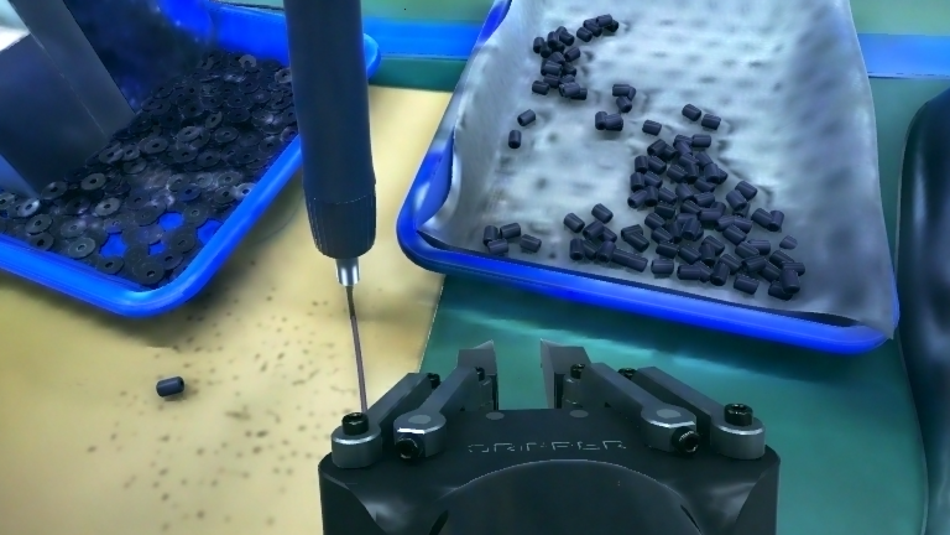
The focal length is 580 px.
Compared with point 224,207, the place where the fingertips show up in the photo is lower.
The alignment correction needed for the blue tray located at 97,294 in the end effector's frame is 20.2 cm left and 1.1 cm up.
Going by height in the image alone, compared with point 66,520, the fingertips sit higher.
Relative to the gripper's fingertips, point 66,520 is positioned 19.6 cm left, 8.2 cm down and 0.8 cm forward.
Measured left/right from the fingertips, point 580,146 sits 5.1 cm right.
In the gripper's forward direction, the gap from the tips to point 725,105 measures 18.2 cm.
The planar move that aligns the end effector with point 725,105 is 15.2 cm right and 11.4 cm up.
